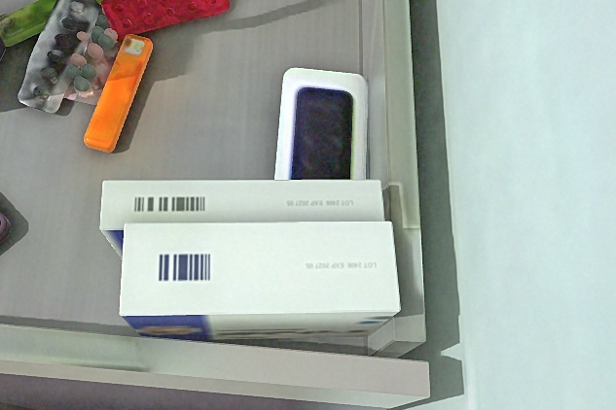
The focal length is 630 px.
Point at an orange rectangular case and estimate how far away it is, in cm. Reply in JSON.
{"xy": [115, 104], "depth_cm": 38.3}
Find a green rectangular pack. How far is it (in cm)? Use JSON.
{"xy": [32, 18], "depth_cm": 40.0}
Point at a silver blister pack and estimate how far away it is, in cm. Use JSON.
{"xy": [62, 30], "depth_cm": 39.9}
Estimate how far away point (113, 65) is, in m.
0.394
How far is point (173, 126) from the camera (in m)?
0.392
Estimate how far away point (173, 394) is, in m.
0.394
